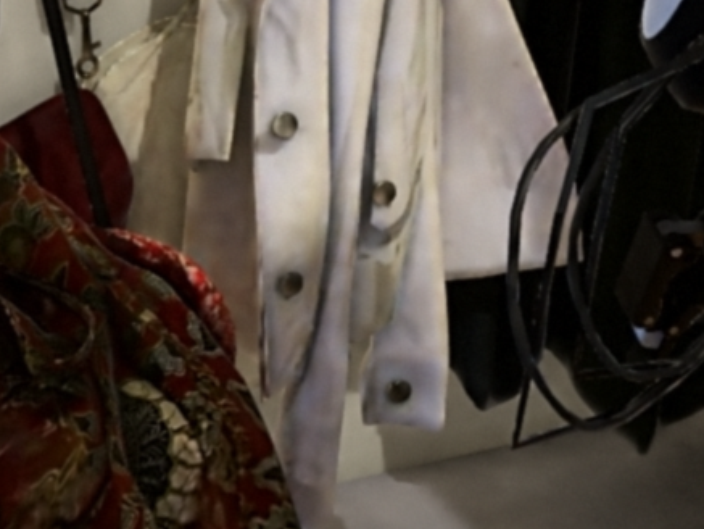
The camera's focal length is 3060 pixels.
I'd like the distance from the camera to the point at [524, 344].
1.26 meters.
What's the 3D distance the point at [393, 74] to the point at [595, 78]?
0.21 meters.
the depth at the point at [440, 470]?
2.30 meters.
